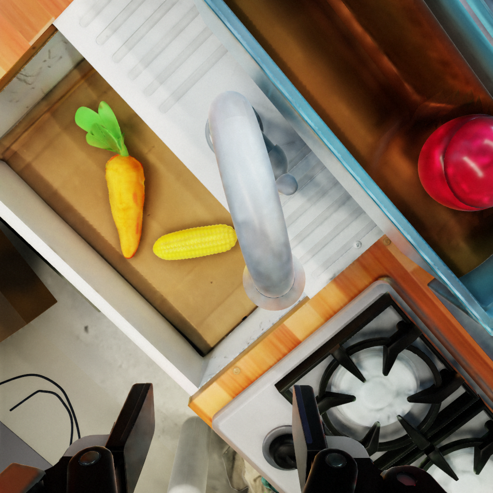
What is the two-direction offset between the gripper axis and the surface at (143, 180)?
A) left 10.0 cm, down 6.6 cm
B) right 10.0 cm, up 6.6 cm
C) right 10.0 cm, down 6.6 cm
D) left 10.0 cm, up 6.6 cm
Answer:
D
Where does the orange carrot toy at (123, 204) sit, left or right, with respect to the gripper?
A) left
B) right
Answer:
A
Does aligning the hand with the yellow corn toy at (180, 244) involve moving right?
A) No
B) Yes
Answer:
A
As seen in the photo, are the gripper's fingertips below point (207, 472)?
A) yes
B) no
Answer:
B
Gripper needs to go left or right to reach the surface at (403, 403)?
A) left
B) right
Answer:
B
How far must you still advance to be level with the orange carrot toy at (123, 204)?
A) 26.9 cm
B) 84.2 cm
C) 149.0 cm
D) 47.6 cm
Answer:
A
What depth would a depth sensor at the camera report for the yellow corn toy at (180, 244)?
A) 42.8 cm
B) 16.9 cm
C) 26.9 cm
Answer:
A
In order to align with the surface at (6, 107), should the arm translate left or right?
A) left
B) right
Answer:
A
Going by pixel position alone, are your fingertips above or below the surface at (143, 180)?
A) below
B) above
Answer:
A
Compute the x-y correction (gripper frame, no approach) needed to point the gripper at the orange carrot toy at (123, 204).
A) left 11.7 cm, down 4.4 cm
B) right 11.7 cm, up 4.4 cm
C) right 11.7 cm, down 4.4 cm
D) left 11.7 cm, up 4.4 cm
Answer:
D
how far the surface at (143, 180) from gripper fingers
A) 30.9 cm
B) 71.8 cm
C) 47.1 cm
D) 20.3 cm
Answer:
A
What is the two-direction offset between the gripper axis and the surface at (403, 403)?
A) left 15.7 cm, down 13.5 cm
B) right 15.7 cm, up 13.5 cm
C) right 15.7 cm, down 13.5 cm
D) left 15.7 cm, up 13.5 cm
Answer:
C
